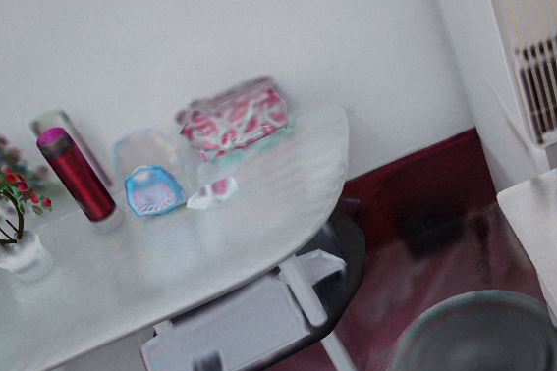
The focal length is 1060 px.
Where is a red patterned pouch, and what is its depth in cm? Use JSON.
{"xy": [240, 130], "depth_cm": 214.3}
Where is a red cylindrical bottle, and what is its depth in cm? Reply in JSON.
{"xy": [93, 193], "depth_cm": 207.3}
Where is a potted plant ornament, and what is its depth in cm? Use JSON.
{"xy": [25, 259], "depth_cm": 204.1}
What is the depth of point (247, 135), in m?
2.163
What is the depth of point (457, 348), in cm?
177.7
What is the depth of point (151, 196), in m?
2.050
